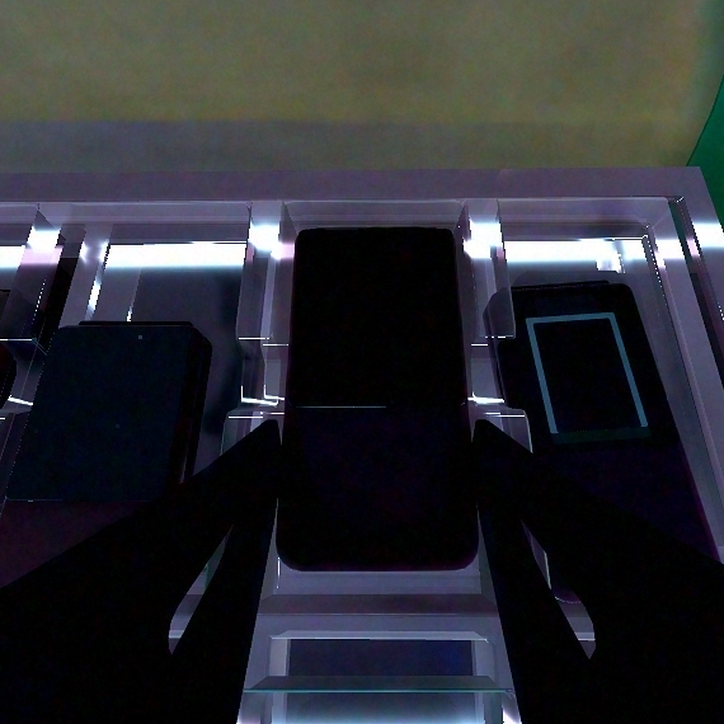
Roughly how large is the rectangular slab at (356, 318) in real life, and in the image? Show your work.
True size ≈ 5.0 cm
Endpoints: (293, 318), (459, 318)
Size in pixels = 459 - 293 = 166 px
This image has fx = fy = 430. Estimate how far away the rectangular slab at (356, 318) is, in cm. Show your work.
Depth = focal length * true size / size in pixels = 430 * 5.0 / 166 = 13.0 cm
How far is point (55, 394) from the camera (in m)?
0.144
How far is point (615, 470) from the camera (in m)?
0.135
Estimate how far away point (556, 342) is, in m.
0.150
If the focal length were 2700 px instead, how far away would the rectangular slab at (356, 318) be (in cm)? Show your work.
Depth = focal length * true size / size in pixels = 2700 * 5.0 / 166 = 81.3 cm
